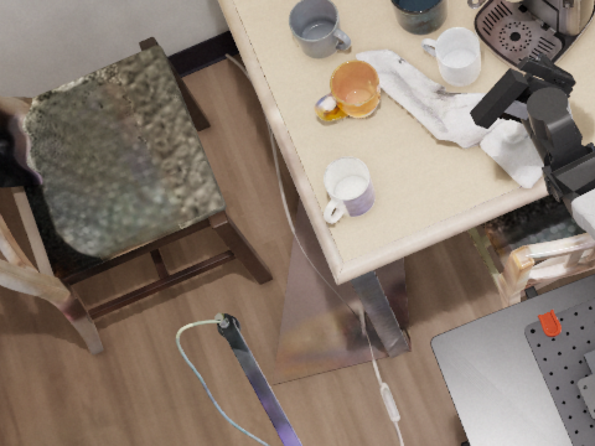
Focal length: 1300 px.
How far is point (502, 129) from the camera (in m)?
2.210
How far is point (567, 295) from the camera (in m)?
2.154
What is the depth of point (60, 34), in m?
2.888
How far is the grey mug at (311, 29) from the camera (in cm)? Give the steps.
Actual span: about 8.4 cm
Edges: (295, 37), (339, 17)
Span in the image = sqrt((339 - 295)^2 + (37 - 17)^2) = 48 px
Distance from the camera = focal length * actual span / span in the image = 1300 * 8.4 / 48 = 227.5 cm
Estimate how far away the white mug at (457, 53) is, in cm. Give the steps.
Actual span: about 10.6 cm
Edges: (442, 32), (475, 80)
Span in the image = sqrt((475 - 442)^2 + (80 - 32)^2) = 58 px
Distance from the camera = focal length * actual span / span in the image = 1300 * 10.6 / 58 = 237.6 cm
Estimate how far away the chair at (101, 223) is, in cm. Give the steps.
Actual span: about 49.3 cm
Edges: (46, 91), (134, 302)
Span in the image = sqrt((134 - 46)^2 + (302 - 91)^2) = 229 px
Distance from the camera = focal length * actual span / span in the image = 1300 * 49.3 / 229 = 279.9 cm
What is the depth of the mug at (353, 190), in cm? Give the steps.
Actual span: about 8.3 cm
Edges: (327, 190), (374, 190)
Span in the image = 374 - 327 = 47 px
Distance from the camera = focal length * actual span / span in the image = 1300 * 8.3 / 47 = 229.6 cm
